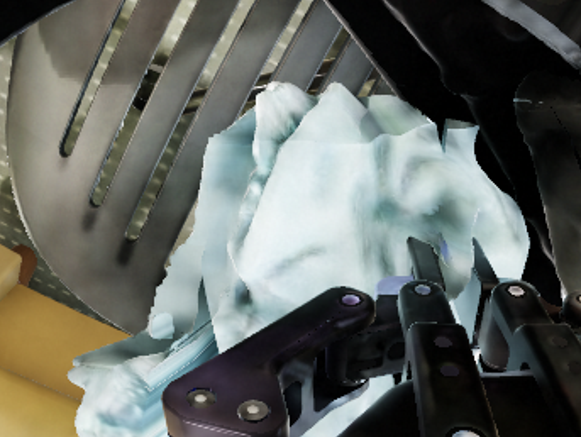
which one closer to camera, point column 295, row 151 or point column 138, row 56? Point column 295, row 151
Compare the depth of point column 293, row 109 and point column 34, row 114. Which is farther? Point column 34, row 114
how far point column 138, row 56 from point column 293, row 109 9.3 centimetres
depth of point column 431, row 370 8.8 centimetres
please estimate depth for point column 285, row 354 10.1 centimetres
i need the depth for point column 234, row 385 9.1 centimetres
